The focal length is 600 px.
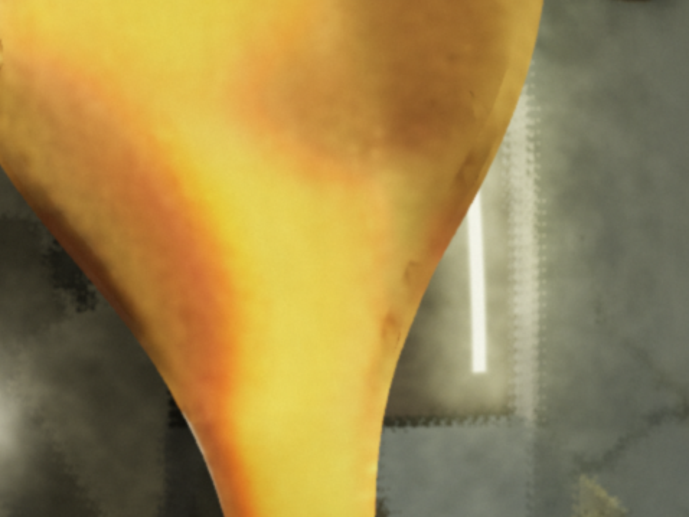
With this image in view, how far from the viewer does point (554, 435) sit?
153 millimetres

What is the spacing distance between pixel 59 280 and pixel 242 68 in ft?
0.315

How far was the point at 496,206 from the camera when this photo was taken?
0.149 m

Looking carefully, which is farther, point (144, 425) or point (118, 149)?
point (144, 425)

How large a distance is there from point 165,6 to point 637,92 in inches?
5.41

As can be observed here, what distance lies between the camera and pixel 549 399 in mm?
153

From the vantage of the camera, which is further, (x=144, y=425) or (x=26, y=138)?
(x=144, y=425)

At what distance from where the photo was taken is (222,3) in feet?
0.215

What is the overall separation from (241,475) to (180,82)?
0.151 feet

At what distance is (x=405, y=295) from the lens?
2.43 inches

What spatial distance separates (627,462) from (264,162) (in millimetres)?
147

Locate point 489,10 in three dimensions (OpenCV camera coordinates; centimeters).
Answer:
(1.5, -2.5, 5.6)

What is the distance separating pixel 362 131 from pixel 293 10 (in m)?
0.017

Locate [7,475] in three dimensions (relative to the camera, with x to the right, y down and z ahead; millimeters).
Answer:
(-92, 56, 136)

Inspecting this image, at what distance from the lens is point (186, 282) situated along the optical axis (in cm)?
6.6

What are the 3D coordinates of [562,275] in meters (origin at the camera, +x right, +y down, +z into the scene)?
(0.058, 0.003, 0.152)

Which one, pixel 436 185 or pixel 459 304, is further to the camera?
pixel 459 304

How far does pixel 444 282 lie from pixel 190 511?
0.089 metres

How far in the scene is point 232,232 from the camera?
0.067 metres

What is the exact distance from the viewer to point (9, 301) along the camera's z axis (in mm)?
136

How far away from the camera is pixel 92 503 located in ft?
0.457
